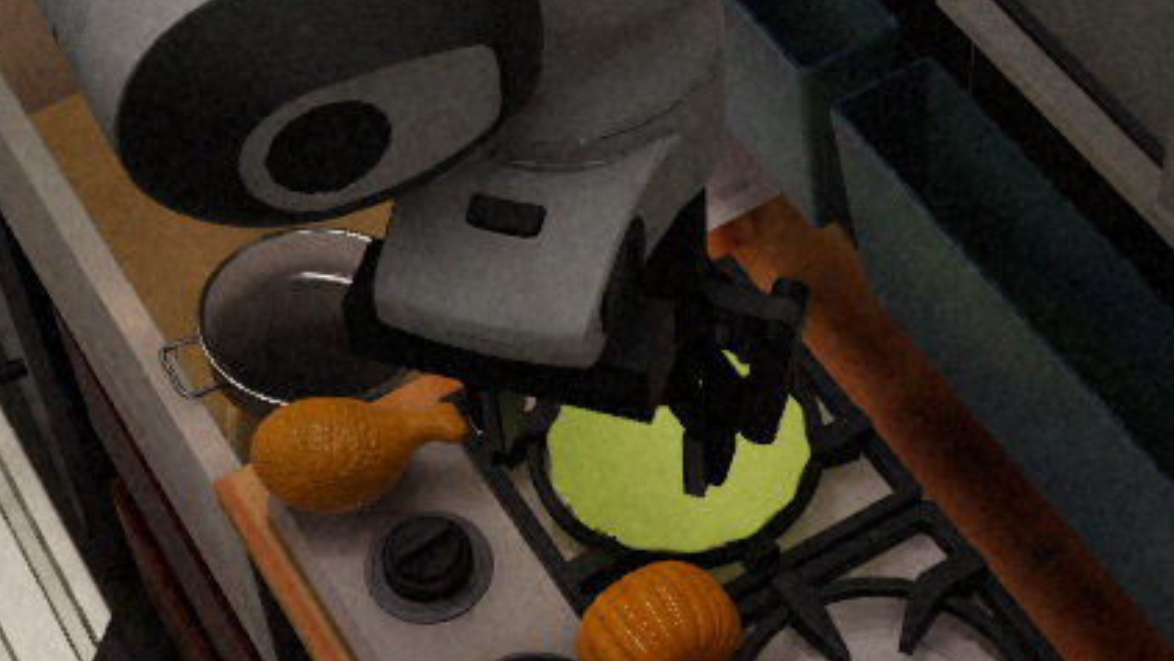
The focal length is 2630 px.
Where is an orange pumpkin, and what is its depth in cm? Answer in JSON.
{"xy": [631, 645], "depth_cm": 99.9}
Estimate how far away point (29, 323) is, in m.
1.54
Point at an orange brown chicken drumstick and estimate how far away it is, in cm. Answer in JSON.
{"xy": [367, 440], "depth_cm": 106.6}
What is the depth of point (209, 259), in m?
1.33
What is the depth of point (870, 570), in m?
1.05
